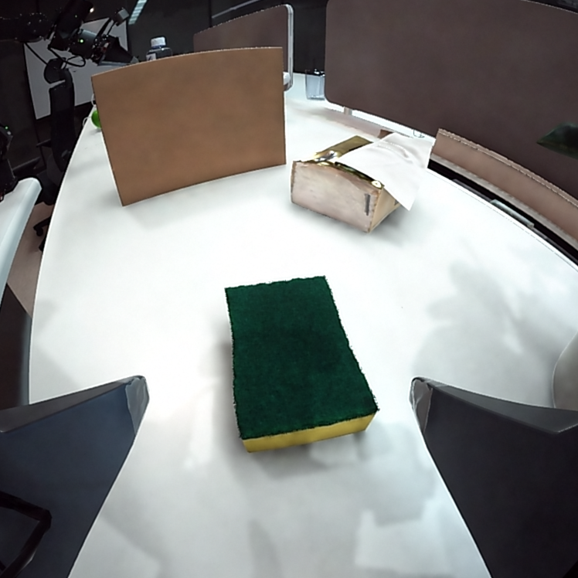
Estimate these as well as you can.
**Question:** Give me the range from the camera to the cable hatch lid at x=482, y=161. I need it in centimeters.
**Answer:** 42.3 cm.

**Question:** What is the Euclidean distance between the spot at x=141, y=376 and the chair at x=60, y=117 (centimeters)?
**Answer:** 192.7 cm.

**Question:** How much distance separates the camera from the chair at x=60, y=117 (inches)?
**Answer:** 46.7 in.

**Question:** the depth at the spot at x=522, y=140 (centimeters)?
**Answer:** 36.4 cm.

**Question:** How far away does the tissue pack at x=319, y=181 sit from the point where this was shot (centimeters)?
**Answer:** 29.9 cm.

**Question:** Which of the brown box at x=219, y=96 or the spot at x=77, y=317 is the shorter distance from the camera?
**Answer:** The spot at x=77, y=317.

